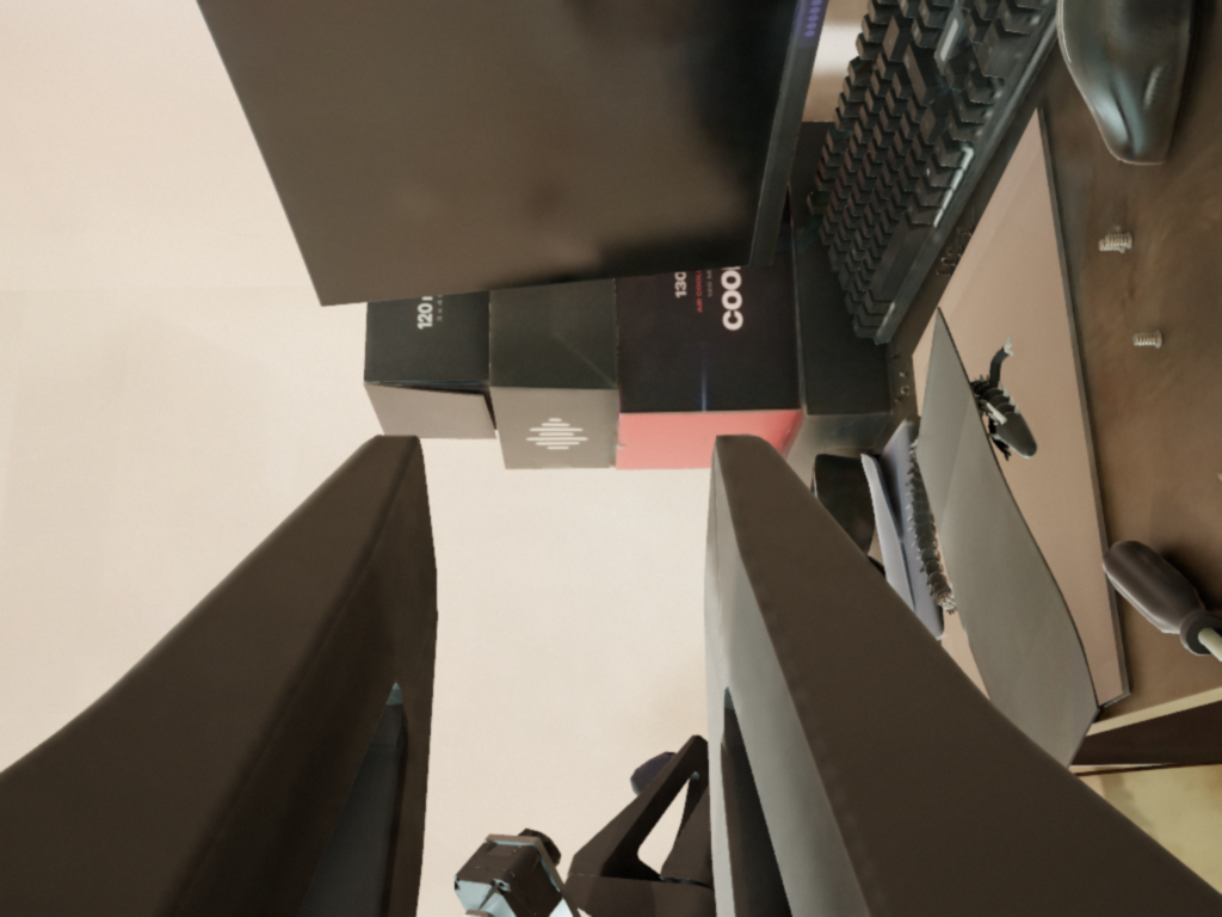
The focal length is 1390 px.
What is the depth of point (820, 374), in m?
1.014
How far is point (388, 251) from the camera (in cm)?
92.3
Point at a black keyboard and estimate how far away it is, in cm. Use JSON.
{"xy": [923, 165], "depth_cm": 79.7}
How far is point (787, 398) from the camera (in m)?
1.029
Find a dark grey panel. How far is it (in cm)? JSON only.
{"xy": [1026, 628], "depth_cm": 66.8}
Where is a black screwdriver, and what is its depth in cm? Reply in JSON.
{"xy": [1145, 566], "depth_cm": 51.0}
